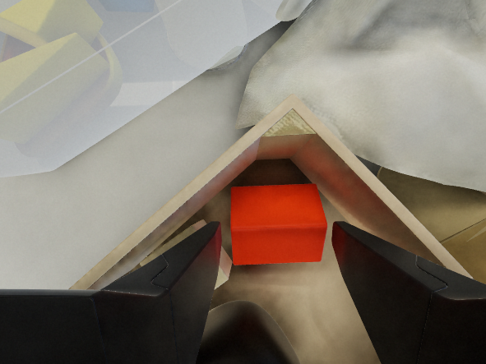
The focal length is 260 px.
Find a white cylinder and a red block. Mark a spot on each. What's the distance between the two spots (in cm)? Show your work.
White cylinder: pixel (229, 56), depth ≈ 14.9 cm
Red block: pixel (303, 228), depth ≈ 10.6 cm
Offset across the image ≈ 9.6 cm
Depth offset = 14.9 - 10.6 = 4.3 cm
Total distance = sqrt(offset across the image^2 + depth offset^2) = sqrt(9.6^2 + 4.3^2) = 10.5 cm
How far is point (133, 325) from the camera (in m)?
0.043
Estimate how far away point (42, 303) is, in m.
0.034
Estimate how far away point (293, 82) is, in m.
0.117
